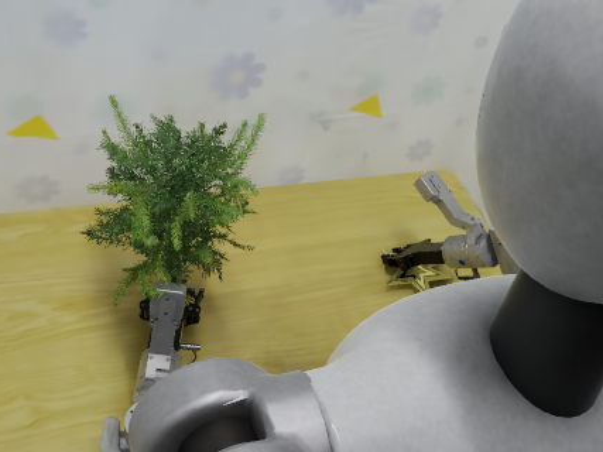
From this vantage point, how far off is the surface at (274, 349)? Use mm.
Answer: ~1025 mm
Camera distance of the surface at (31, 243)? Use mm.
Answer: ~1079 mm
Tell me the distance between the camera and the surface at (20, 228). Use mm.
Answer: ~1096 mm
